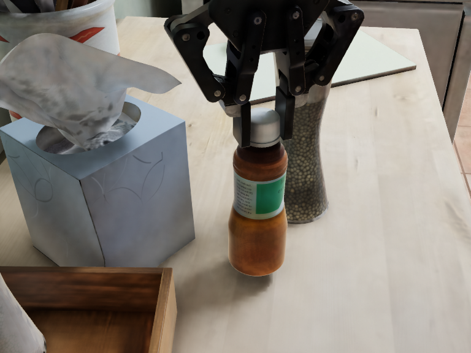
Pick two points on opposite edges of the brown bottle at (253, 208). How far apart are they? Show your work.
Actual size: about 4.5 cm
Edges: (231, 208), (285, 208)
Apparent size = 285 - 231 = 54 px
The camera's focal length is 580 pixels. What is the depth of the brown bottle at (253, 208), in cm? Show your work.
Distance = focal length * actual size / apparent size = 580 * 4.5 / 54 = 48.3 cm
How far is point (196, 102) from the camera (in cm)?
79.1
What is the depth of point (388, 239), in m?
0.559
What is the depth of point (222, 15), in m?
0.367
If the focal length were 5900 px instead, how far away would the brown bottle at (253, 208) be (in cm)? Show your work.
Distance = focal length * actual size / apparent size = 5900 * 4.5 / 54 = 491.7 cm
